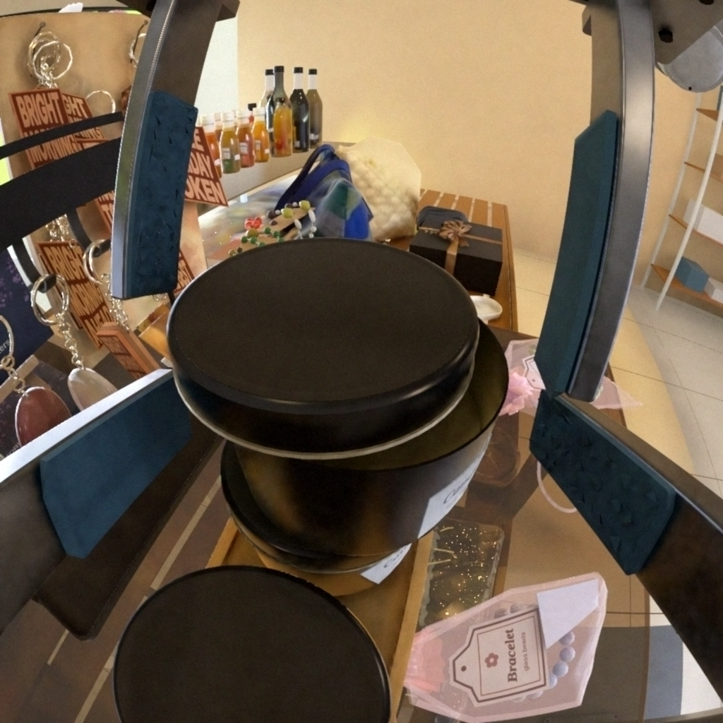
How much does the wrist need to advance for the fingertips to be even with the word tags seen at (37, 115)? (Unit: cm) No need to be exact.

It's 6 centimetres.

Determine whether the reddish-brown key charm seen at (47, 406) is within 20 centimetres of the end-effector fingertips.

yes

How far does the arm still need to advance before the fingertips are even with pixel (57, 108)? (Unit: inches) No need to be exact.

3 inches along the approach axis.

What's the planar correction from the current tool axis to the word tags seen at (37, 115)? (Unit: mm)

It's 188 millimetres to the left and 144 millimetres up.

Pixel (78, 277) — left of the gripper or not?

yes

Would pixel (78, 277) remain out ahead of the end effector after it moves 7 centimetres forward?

yes

